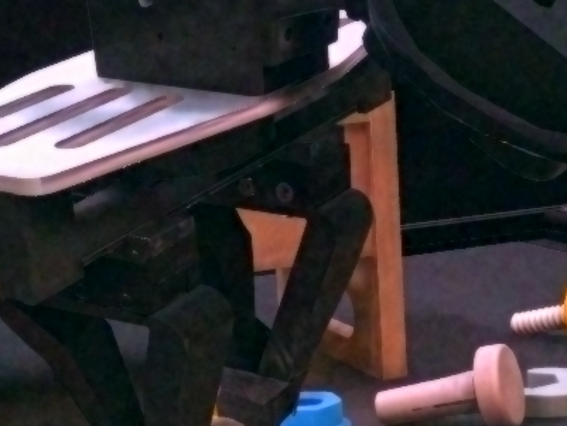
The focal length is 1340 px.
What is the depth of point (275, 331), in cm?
35.6
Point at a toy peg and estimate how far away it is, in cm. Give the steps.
Location: (492, 375)
Endpoints: (376, 410), (523, 383)
Size in pixels = √((523 - 376)² + (410 - 383)²) = 149 px
Real size ≈ 5.9 cm
Depth = focal length · real size / size in pixels = 1340 · 5.9 / 149 = 53.1 cm
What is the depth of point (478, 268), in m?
0.866
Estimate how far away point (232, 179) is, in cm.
31.2
